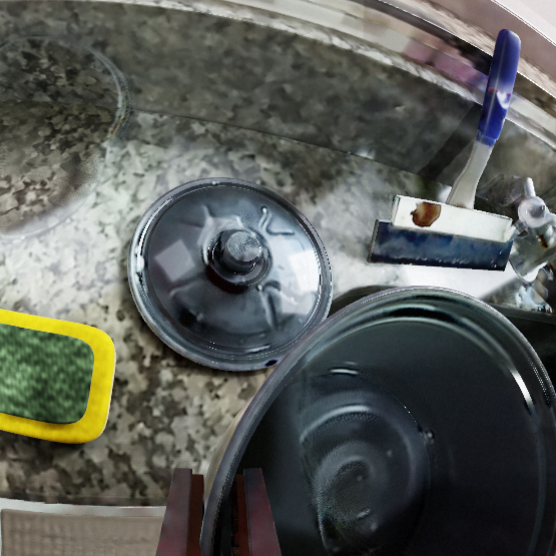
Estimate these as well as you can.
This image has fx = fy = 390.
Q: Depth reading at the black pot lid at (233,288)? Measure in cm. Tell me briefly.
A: About 23.0 centimeters from the camera.
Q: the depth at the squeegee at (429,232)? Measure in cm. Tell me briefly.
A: Close to 29.3 centimeters.
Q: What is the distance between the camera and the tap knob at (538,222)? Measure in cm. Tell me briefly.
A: It's about 28.0 centimeters away.
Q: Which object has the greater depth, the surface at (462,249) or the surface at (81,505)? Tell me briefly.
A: The surface at (462,249) is further away.
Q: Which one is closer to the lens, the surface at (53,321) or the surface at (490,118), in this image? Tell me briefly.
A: Should be the surface at (53,321).
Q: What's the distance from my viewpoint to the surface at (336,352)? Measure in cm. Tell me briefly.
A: 14.3 centimeters, roughly.
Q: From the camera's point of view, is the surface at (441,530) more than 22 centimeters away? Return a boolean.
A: false
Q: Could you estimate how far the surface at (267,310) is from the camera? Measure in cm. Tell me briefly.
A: It's 23.4 centimeters away.
